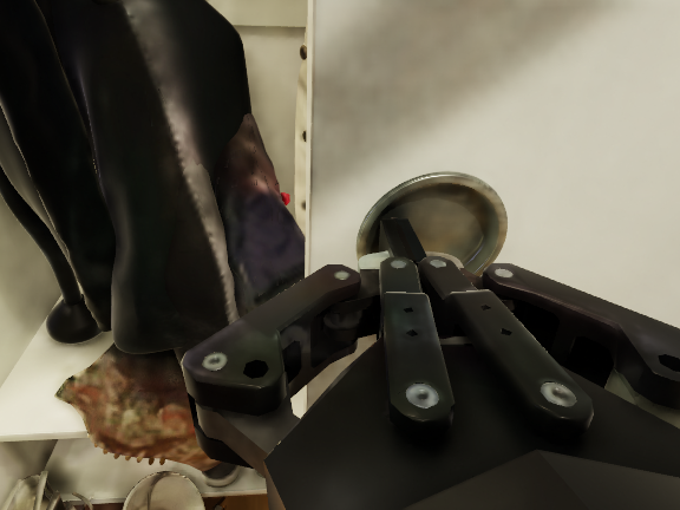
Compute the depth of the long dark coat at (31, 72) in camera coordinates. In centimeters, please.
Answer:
The long dark coat at (31, 72) has a depth from the camera of 41.8cm.
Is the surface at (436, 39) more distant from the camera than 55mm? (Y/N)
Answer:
Y
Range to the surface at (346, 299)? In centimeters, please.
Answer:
Looking through the camera, the surface at (346, 299) is about 12.0cm away.
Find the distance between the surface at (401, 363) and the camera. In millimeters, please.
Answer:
From the lens, the surface at (401, 363) is about 83mm away.
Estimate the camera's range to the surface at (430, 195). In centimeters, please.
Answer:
The z-distance from the camera to the surface at (430, 195) is 16.5cm.
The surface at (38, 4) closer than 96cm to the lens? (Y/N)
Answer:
Y
